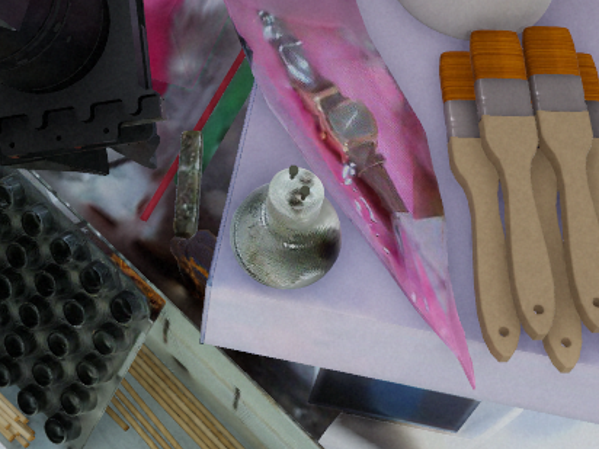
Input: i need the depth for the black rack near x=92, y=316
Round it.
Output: Close to 59 centimeters.
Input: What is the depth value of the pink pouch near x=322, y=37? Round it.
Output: Around 54 centimeters.
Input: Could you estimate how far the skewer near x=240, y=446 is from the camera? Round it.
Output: Roughly 63 centimeters.
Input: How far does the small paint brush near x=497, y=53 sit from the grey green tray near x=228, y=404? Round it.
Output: Best guess: 23 centimeters.
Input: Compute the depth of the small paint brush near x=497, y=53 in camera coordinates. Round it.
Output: Roughly 54 centimeters.
